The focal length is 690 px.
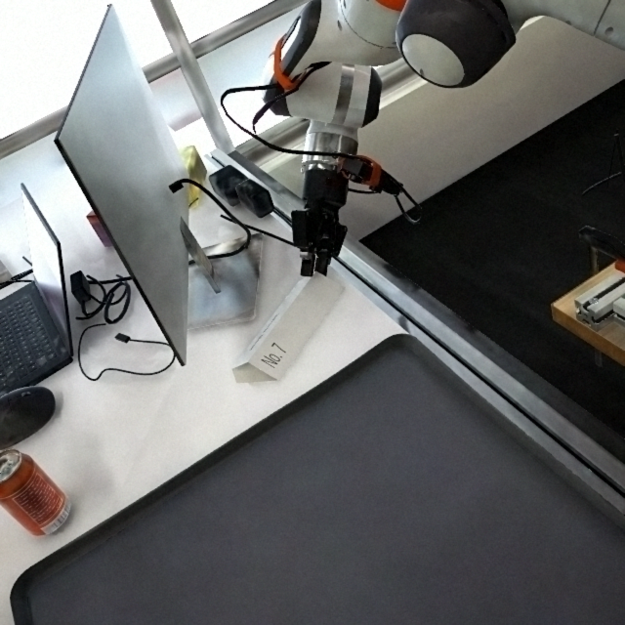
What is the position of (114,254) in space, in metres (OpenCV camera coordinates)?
(-0.424, -0.125, 1.483)

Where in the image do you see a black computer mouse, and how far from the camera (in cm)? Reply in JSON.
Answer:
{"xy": [25, 416], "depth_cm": 109.8}

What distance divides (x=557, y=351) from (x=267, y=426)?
1177 mm

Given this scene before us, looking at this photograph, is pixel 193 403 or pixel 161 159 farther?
pixel 161 159

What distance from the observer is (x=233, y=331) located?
1.150 metres

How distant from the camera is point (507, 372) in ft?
3.711

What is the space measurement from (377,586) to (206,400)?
0.415 meters

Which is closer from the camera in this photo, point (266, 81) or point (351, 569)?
point (351, 569)

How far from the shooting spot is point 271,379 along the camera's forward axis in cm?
103.2

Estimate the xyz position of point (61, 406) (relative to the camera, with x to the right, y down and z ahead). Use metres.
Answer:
(-0.417, 0.156, 1.146)

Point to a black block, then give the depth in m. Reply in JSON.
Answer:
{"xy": [262, 202], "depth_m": 1.375}

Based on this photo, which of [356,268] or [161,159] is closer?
[161,159]

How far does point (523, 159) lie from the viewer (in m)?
2.614

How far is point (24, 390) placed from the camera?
3.723 ft

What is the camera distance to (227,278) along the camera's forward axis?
4.131 ft

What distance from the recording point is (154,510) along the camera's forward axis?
912 mm

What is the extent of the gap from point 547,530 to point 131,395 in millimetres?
667

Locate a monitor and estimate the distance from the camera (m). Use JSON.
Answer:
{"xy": [101, 147], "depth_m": 0.870}

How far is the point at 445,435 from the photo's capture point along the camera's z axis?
2.804ft

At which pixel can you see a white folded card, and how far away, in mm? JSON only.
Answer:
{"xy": [270, 361], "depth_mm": 1040}

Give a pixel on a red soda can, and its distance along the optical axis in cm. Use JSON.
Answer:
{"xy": [45, 509], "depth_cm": 91.2}

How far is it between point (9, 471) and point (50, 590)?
0.518 ft
